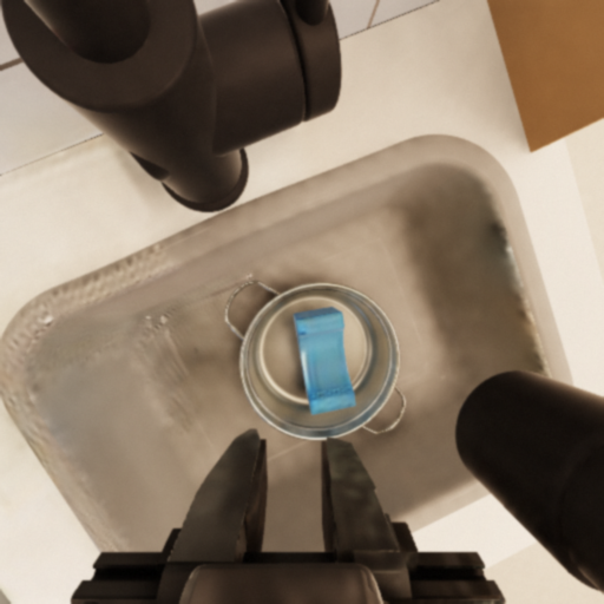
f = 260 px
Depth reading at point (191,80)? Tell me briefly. 2.0 inches or so.
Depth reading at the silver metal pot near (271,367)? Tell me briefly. 7.3 inches or so.
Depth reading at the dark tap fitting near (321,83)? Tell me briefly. 2.7 inches or so.
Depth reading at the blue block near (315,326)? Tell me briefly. 6.1 inches or so.
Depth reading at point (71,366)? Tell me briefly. 5.0 inches or so.
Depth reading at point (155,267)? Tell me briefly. 4.2 inches or so.
